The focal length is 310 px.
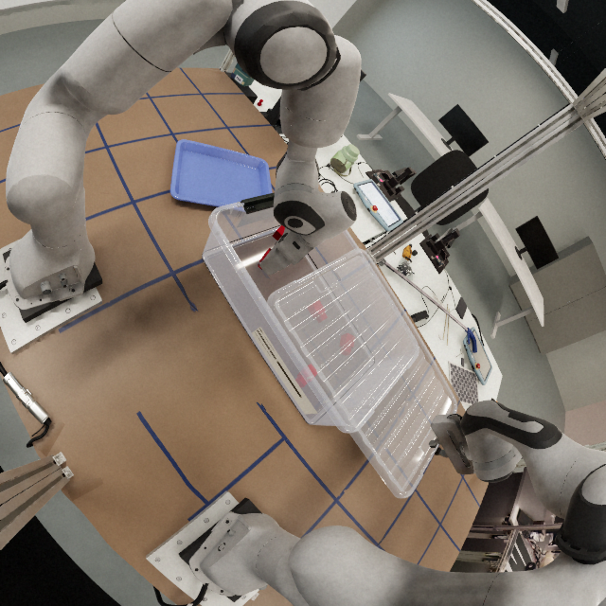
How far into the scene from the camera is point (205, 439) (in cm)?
60.6

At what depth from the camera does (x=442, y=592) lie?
0.184 meters

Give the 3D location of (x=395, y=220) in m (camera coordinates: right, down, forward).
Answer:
(0.477, -0.428, 1.503)

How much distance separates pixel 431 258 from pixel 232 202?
1184 millimetres

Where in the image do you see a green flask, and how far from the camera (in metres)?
(349,152), 1.348 metres

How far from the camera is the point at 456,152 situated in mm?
1910

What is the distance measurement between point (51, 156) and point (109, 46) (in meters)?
0.136

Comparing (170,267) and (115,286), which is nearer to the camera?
(115,286)

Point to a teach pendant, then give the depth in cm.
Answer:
[372, 200], 145.5 cm

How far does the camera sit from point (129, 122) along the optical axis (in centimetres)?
78.9

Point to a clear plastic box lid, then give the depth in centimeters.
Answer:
(381,340), 76.1 centimeters

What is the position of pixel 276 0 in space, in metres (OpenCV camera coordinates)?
(-0.025, -0.292, 0.194)

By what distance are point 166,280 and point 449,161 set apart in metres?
2.168

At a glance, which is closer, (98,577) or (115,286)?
(115,286)

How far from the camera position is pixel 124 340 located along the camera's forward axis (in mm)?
589

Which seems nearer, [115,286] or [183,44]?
[183,44]

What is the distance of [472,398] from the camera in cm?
136.5

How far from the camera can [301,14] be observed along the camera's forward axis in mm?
191

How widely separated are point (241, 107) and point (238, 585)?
1.568m

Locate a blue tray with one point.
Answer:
(198, 171)

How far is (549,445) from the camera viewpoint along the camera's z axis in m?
0.316

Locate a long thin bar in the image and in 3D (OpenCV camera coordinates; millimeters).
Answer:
(473, 340), at (919, 201, 1473)
